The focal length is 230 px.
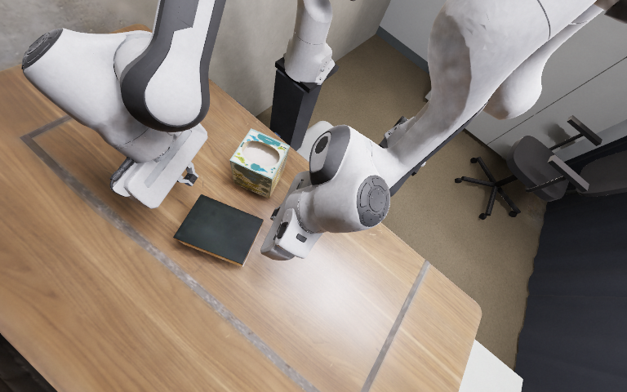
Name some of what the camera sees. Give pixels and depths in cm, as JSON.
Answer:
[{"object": "black lid", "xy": [218, 235], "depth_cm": 51.4}, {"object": "teal bird tissue box", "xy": [260, 157], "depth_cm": 59.6}]

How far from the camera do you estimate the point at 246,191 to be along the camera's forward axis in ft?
2.147

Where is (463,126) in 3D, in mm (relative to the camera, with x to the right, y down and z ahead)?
(221, -102, 334)

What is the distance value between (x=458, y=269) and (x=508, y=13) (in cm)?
194.7

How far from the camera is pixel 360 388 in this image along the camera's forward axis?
0.539 m

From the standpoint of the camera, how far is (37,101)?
1.992 ft

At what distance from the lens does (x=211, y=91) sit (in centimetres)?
75.6

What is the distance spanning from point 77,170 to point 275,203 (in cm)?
49.8

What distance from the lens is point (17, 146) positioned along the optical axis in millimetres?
555

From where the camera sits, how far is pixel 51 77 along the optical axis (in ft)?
0.894

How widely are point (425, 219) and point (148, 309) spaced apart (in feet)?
6.137

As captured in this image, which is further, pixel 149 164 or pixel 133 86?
pixel 149 164

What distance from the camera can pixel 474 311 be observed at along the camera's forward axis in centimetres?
68.7

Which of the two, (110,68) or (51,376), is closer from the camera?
(110,68)

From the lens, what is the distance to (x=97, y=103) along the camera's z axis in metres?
0.308

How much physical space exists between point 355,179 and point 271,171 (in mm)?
298

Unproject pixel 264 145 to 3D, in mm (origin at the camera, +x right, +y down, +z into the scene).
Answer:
(-133, -138, 622)

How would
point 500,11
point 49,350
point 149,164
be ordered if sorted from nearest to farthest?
point 500,11 → point 149,164 → point 49,350
